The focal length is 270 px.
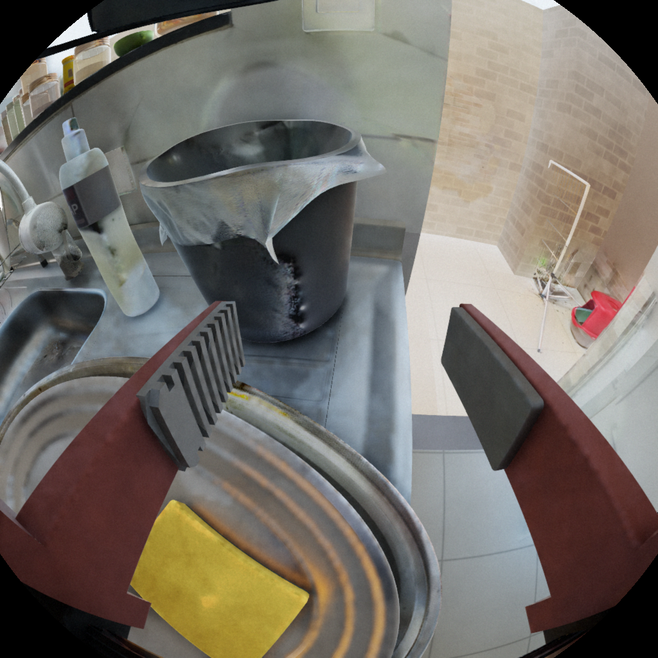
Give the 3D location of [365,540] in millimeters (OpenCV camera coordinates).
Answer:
(22, 124, 127)

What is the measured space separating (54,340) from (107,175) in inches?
20.32

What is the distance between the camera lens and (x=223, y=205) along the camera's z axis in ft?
0.442

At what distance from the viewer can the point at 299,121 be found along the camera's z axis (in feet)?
0.751

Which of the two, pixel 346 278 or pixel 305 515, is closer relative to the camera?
pixel 305 515

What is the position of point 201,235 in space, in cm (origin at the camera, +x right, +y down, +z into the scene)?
(-8.2, -6.0, 15.7)

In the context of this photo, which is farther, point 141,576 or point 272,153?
point 272,153

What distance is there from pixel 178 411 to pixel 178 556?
0.550 feet

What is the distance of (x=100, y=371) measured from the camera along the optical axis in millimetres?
213

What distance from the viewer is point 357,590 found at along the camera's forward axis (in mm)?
111

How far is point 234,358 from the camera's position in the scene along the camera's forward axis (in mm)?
72

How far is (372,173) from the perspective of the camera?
6.50 inches

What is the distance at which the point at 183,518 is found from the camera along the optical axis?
0.135 m

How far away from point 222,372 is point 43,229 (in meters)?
0.556

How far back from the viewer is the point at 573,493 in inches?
0.89

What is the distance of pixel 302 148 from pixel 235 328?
0.836ft
